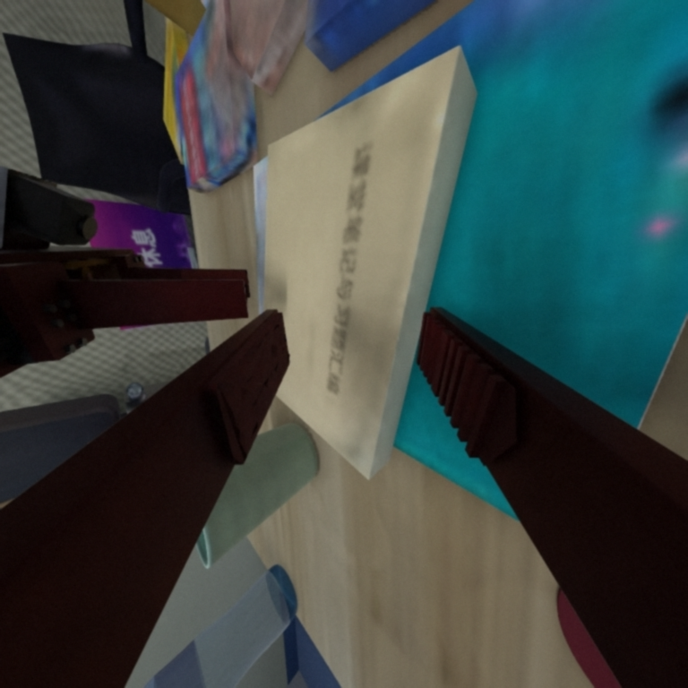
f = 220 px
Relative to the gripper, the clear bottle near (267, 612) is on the left.
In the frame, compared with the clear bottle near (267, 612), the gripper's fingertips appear higher.
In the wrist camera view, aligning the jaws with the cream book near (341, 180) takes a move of 0.5 centimetres left and 5.9 centimetres up.
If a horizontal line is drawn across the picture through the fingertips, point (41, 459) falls below it.
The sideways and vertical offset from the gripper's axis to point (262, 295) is 9.1 centimetres left and 2.0 centimetres down.
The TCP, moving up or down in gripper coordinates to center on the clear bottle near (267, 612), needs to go 40.7 centimetres down.
